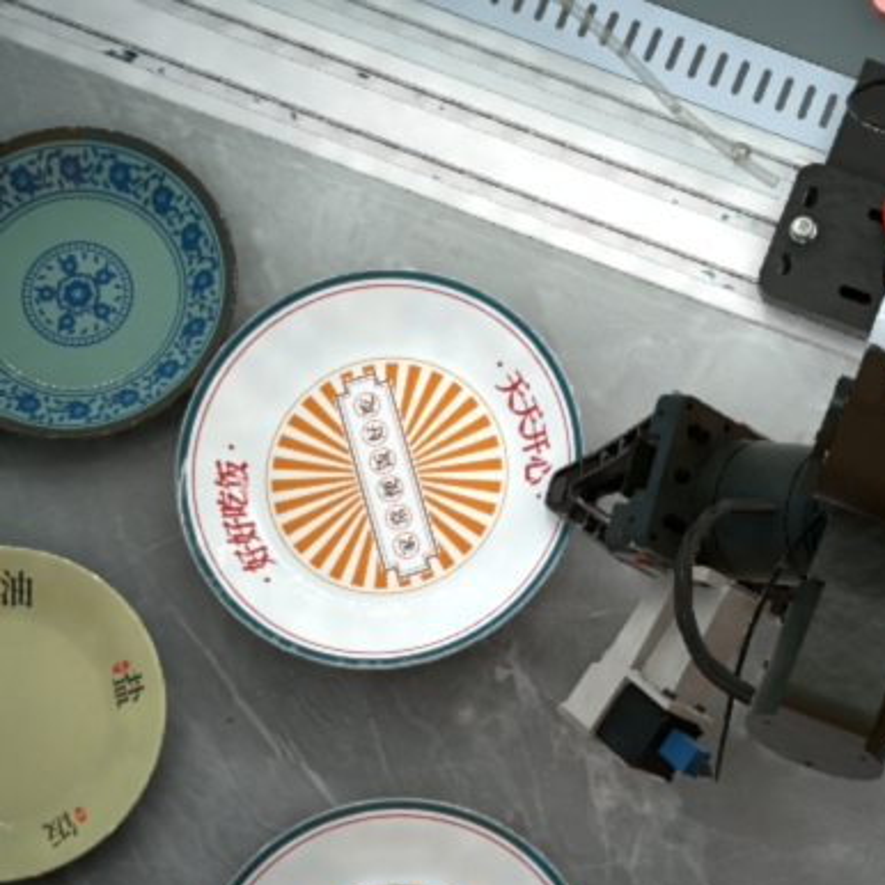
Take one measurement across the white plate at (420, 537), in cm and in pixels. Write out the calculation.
True size ≈ 17.7 cm
Opposite edges: (343, 666), (413, 268)
Size in pixels = √((413 - 343)² + (666 - 268)²) = 404 px
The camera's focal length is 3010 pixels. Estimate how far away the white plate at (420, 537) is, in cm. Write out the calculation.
Distance = focal length × true size / size in pixels = 3010 × 17.7 / 404 = 131.9 cm
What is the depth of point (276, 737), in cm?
132.3
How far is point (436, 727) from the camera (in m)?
1.327
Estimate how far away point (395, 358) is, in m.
1.316
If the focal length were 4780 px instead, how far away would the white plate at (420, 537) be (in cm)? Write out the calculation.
Distance = focal length × true size / size in pixels = 4780 × 17.7 / 404 = 209.4 cm
